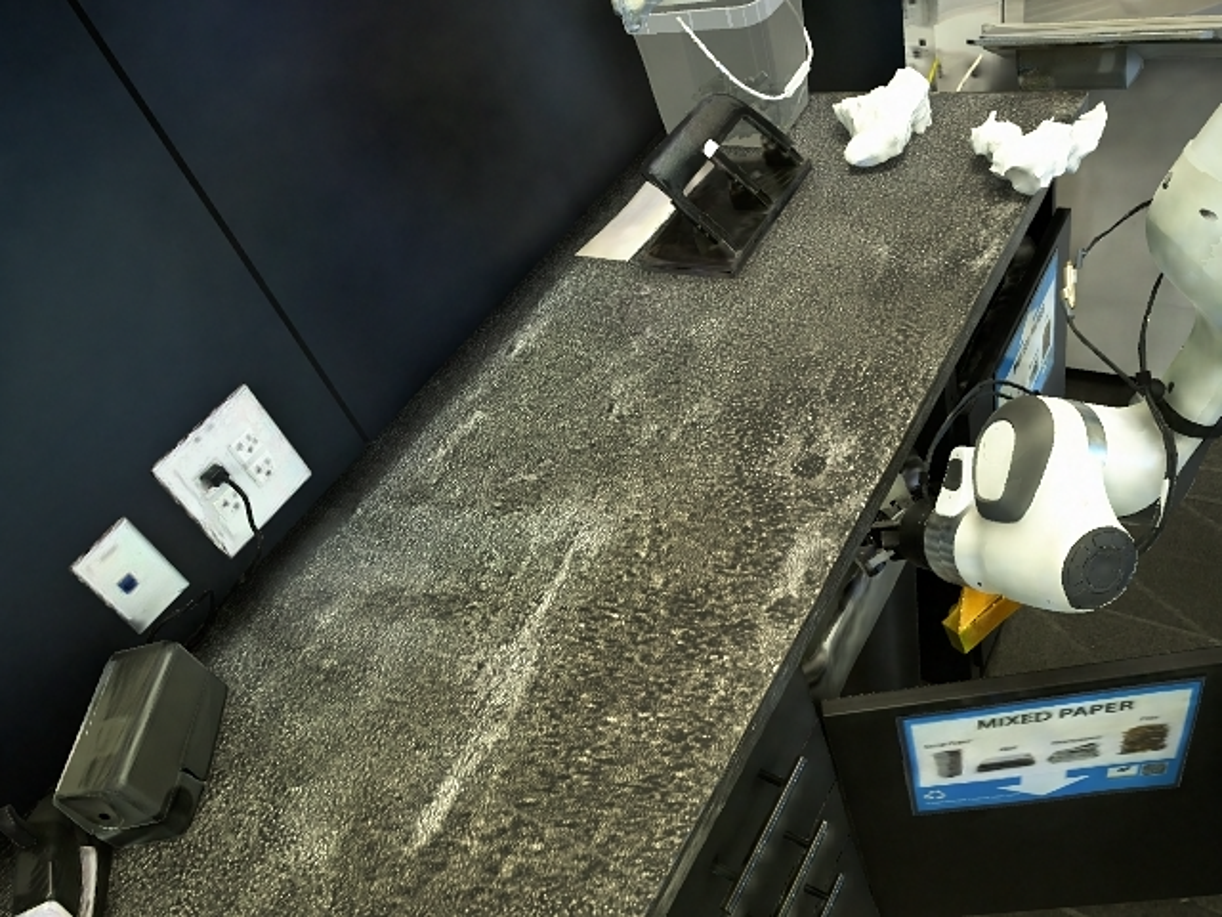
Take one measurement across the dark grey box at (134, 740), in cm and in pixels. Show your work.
True size ≈ 12.3 cm
Edge pixels: (84, 720), (209, 770)
Apparent size = √((209 − 84)² + (770 − 720)²) = 135 px
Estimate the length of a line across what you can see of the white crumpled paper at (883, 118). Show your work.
True size ≈ 11.6 cm
Edge pixels: (851, 137), (927, 95)
Apparent size = √((927 − 851)² + (137 − 95)²) = 87 px
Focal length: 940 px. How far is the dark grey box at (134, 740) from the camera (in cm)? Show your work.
Distance = focal length × true size ÷ apparent size = 940 × 12.3 ÷ 135 = 85.6 cm
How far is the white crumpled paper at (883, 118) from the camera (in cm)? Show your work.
Distance = focal length × true size ÷ apparent size = 940 × 11.6 ÷ 87 = 125.3 cm
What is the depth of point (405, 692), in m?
0.918
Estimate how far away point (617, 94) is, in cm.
147.5
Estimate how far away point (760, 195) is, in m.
1.289
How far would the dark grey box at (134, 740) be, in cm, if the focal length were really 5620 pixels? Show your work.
Distance = focal length × true size ÷ apparent size = 5620 × 12.3 ÷ 135 = 512.0 cm
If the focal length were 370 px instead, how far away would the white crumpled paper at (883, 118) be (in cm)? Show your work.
Distance = focal length × true size ÷ apparent size = 370 × 11.6 ÷ 87 = 49.3 cm
